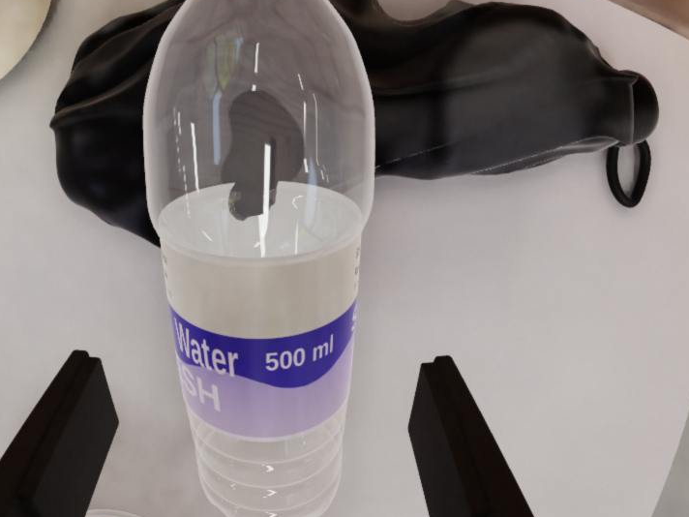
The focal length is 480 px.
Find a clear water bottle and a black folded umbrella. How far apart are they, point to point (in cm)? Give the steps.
Clear water bottle: pixel (273, 112), depth ≈ 10.1 cm
Black folded umbrella: pixel (520, 81), depth ≈ 16.3 cm
Difference across the image ≈ 9.3 cm
Depth difference = 16.3 - 10.1 = 6.2 cm
Straight-line distance = √(difference across the image² + depth difference²) = √(9.3² + 6.2²) = 11.2 cm
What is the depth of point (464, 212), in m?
0.223
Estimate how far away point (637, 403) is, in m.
0.209
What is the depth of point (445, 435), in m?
0.077
